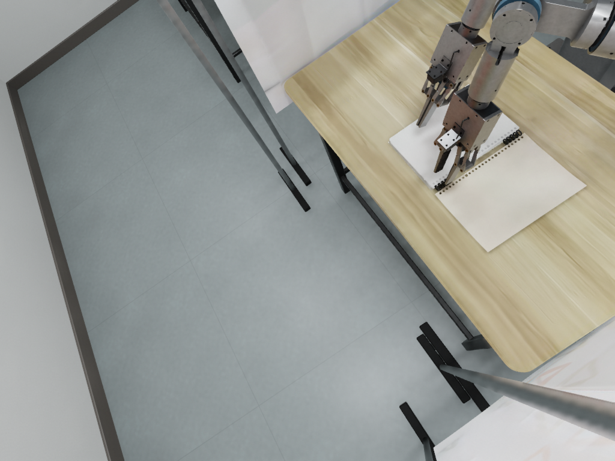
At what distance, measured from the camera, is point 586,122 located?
0.843 meters

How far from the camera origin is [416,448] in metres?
1.350

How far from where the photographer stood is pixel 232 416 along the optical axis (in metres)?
1.568

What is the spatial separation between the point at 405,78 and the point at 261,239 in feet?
3.480

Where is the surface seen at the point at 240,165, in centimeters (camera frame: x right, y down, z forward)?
(-37.5, -36.5, 200.0)

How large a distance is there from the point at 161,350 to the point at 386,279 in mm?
1149

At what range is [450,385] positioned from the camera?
4.526 feet

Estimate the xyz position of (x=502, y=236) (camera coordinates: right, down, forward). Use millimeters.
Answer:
(441, 13, 805)

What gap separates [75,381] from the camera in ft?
5.485

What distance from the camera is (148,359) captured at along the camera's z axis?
1762 mm

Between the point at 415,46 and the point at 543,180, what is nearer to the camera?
the point at 543,180

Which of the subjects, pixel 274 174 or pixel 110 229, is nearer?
pixel 274 174

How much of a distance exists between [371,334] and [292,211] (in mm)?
709

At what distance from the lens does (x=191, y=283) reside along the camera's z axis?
72.34 inches

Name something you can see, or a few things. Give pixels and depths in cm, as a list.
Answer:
- beige notebook cover (522, 198): 82.3 cm

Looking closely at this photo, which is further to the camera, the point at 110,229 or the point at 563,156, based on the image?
the point at 110,229

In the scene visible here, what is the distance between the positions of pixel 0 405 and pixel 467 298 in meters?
1.662

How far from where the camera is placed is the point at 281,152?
6.305ft
